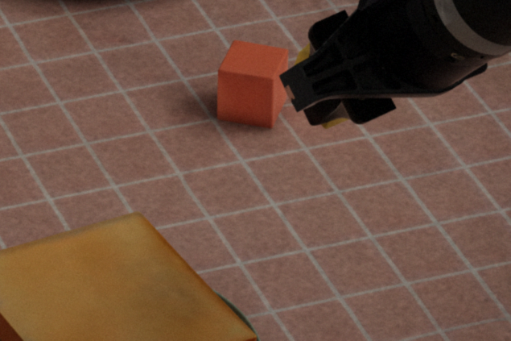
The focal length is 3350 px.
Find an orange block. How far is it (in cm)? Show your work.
Pixel: (248, 88)
Opposite edges: (245, 124), (259, 44)
Size in the image = √((259 - 245)² + (124 - 44)²) = 81 px
Real size ≈ 4.8 cm
Depth = focal length · real size / size in the image = 3350 · 4.8 / 81 = 198.5 cm
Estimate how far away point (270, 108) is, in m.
1.936
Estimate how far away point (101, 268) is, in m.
1.718
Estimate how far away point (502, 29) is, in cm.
152.1
